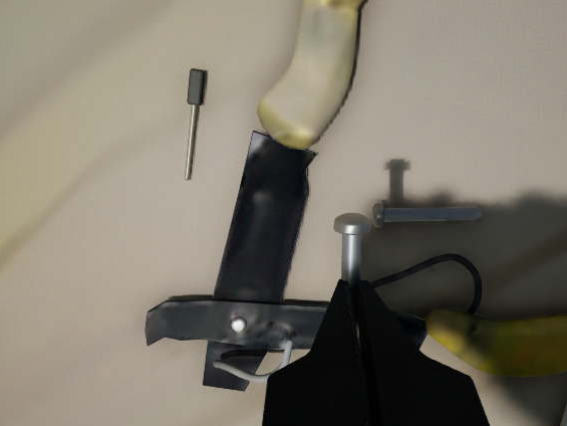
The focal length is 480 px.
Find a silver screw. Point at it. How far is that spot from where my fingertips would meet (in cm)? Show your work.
Where the fingertips would meet: pixel (350, 279), depth: about 9.9 cm
Silver screw: pixel (405, 214), depth: about 13.7 cm
Forward = object depth - fingertip depth = 13.7 - 9.9 = 3.8 cm
Right of the fingertips: about 1.8 cm
Down from the fingertips: about -1.5 cm
Distance = sqrt(forward^2 + right^2 + down^2) = sqrt(3.8^2 + 1.8^2 + (-1.5)^2) = 4.5 cm
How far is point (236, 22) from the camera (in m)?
0.129
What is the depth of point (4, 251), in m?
0.144
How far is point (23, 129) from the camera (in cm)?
13.6
